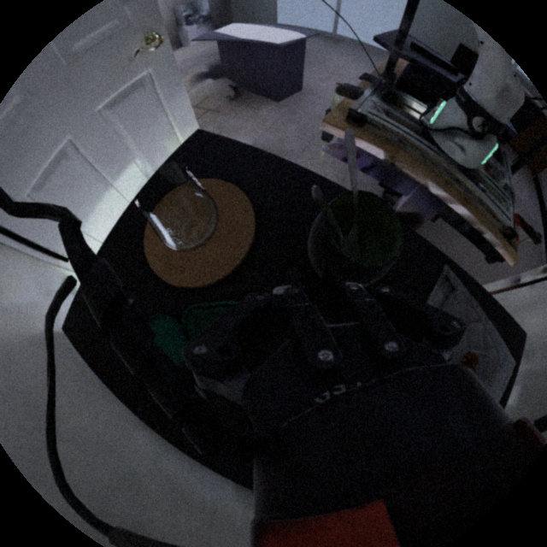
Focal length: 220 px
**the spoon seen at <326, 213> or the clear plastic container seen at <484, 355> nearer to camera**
spoon

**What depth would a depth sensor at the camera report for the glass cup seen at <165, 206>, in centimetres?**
28.1

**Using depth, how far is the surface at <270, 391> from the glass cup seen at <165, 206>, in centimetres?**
29.8

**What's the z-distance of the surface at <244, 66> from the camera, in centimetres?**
119.3

